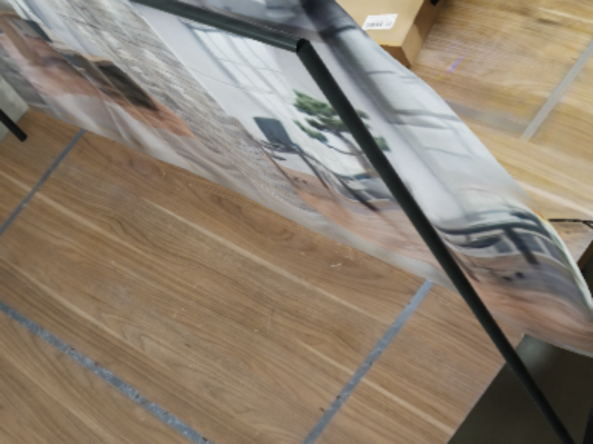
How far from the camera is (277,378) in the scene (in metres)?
2.106

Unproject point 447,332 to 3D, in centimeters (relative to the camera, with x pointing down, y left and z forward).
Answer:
(17.9, -24.5, 200.3)

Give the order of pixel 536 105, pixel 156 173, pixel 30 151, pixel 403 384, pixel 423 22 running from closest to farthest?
pixel 403 384
pixel 536 105
pixel 423 22
pixel 156 173
pixel 30 151

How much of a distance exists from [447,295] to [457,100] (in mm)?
376

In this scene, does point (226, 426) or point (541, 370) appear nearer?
point (226, 426)

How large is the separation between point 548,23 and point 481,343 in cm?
62.2

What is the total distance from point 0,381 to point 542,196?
111.8 cm

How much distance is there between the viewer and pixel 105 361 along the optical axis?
2312 mm

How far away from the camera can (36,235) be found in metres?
2.612

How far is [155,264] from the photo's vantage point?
2.399 meters

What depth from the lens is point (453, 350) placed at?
1.977m

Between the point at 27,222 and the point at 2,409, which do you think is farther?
the point at 27,222

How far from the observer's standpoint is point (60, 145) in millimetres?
2749

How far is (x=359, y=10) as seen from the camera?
237.1cm

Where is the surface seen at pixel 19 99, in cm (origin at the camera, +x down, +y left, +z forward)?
(-28.7, 64.8, 287.9)

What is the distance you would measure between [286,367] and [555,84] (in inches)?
26.49

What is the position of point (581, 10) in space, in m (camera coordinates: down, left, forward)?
(-0.378, -0.507, 2.192)

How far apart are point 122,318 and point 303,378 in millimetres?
447

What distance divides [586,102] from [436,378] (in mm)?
533

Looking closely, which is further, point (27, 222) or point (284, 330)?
point (27, 222)

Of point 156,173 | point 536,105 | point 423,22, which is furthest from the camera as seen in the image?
point 156,173

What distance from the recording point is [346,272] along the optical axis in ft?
7.118

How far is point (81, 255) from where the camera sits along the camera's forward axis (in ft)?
8.242
